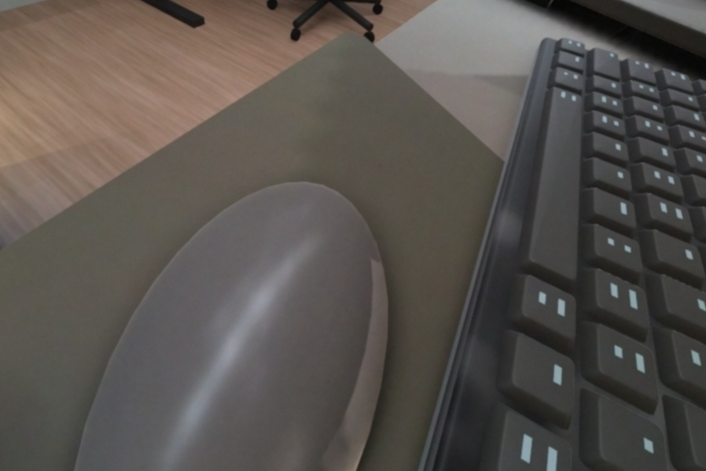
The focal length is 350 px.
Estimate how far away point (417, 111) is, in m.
0.168
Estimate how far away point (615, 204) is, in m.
0.122
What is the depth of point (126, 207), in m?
0.114
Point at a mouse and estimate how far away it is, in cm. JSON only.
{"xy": [218, 417], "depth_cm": 5.3}
